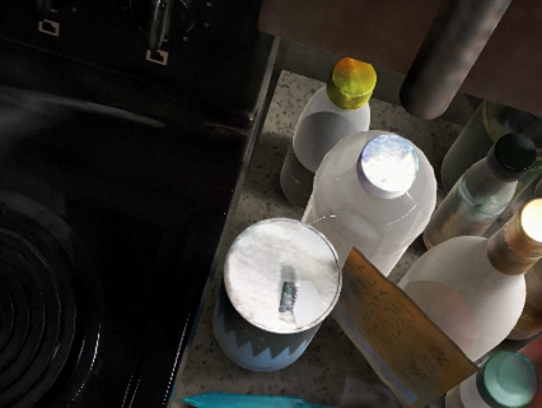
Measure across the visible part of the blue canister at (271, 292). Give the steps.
Actual size ~ 8.1 cm
Endpoints: (224, 261), (320, 325)
Size in the image = sqrt((320 - 224)**2 + (325 - 261)**2) = 115 px
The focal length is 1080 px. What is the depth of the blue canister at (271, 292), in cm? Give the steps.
Depth = focal length * actual size / size in the image = 1080 * 8.1 / 115 = 76.1 cm
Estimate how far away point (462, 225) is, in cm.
83.2
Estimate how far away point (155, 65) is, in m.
0.727
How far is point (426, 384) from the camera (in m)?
0.796
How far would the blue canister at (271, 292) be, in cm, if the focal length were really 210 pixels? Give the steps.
Depth = focal length * actual size / size in the image = 210 * 8.1 / 115 = 14.8 cm
